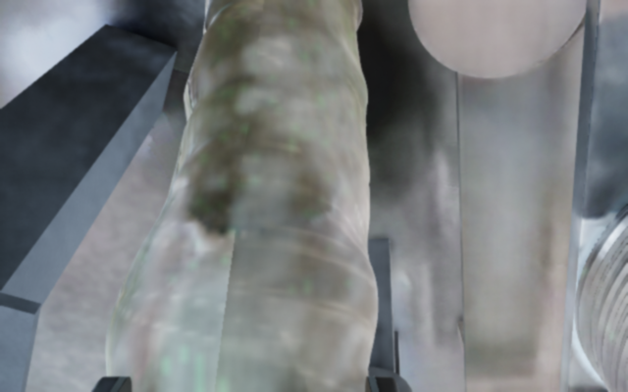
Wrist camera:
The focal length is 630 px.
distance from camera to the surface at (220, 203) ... 190 mm.
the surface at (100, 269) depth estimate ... 1386 mm.
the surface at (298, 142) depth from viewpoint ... 207 mm.
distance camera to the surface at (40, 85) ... 837 mm.
